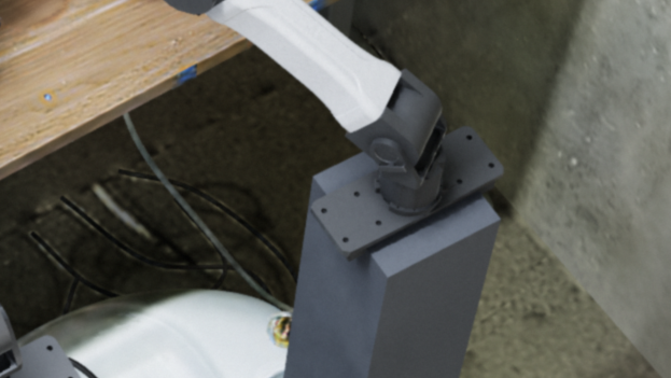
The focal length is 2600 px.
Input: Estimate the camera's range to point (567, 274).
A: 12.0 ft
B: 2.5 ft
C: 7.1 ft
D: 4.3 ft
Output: A
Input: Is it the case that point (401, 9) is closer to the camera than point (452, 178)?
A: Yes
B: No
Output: B
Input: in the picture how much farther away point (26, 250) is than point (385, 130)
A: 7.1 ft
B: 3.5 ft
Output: B
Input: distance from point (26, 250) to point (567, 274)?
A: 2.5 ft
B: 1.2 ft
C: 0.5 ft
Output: A
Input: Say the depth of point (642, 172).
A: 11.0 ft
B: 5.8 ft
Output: A
